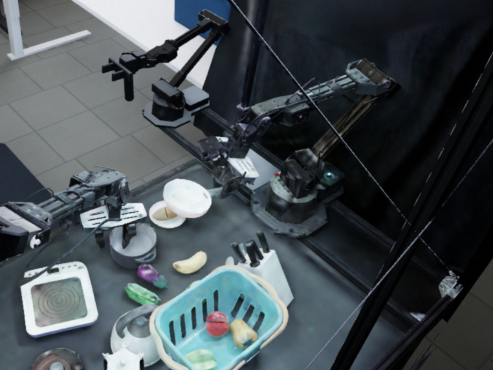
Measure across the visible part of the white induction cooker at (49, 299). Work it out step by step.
Real size ≈ 15.3 cm
Opposite edges: (23, 306), (92, 290)
Size in the image = sqrt((92 - 23)^2 + (306 - 290)^2) = 71 px
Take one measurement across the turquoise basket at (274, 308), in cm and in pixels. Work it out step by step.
Real size ≈ 18.5 cm
Opposite edges: (188, 288), (249, 360)
Size in the image = sqrt((249 - 188)^2 + (360 - 288)^2) = 94 px
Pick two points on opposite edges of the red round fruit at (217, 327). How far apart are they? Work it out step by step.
Real size ≈ 5.4 cm
Opposite edges: (217, 311), (217, 337)
Size in the image = 337 - 311 = 26 px
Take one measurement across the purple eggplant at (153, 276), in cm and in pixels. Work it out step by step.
Real size ≈ 8.3 cm
Opposite edges: (139, 266), (168, 286)
Size in the image = sqrt((168 - 139)^2 + (286 - 266)^2) = 35 px
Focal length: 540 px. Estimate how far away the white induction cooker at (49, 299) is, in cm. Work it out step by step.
Depth = focal length * real size / size in the image = 540 * 15.3 / 71 = 116.4 cm
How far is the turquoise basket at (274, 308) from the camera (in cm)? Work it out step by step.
Depth = focal length * real size / size in the image = 540 * 18.5 / 94 = 106.3 cm
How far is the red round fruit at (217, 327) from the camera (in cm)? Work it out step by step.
Depth = focal length * real size / size in the image = 540 * 5.4 / 26 = 112.2 cm
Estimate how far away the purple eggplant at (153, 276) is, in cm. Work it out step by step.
Depth = focal length * real size / size in the image = 540 * 8.3 / 35 = 128.1 cm
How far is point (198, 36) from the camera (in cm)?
231.1
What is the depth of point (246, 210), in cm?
149.8
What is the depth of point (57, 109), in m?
3.07
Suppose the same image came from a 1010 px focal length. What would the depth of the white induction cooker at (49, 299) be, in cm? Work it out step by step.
Depth = focal length * real size / size in the image = 1010 * 15.3 / 71 = 217.6 cm
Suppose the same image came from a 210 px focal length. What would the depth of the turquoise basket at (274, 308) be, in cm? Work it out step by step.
Depth = focal length * real size / size in the image = 210 * 18.5 / 94 = 41.3 cm
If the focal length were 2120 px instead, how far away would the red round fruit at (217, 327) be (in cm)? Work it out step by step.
Depth = focal length * real size / size in the image = 2120 * 5.4 / 26 = 440.3 cm
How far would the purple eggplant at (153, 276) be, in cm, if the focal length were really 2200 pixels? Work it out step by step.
Depth = focal length * real size / size in the image = 2200 * 8.3 / 35 = 521.7 cm
